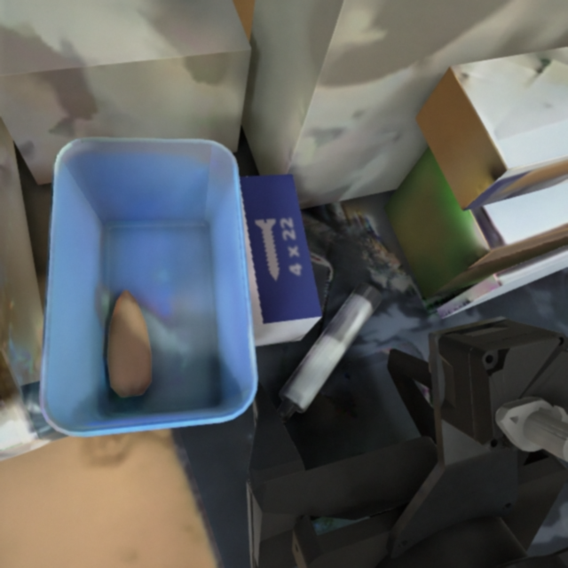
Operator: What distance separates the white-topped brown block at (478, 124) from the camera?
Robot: The estimated depth of the white-topped brown block at (478, 124) from the camera is 7.4 inches.
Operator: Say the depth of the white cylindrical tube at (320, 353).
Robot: The camera is separated from the white cylindrical tube at (320, 353) by 10.1 inches.
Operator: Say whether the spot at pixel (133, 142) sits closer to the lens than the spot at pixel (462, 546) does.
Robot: no
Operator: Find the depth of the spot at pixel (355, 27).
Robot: Along the camera's viewing axis, the spot at pixel (355, 27) is 6.9 inches out.
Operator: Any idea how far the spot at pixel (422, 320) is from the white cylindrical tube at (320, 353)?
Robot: Between the spot at pixel (422, 320) and the white cylindrical tube at (320, 353), the distance is 3.1 inches.
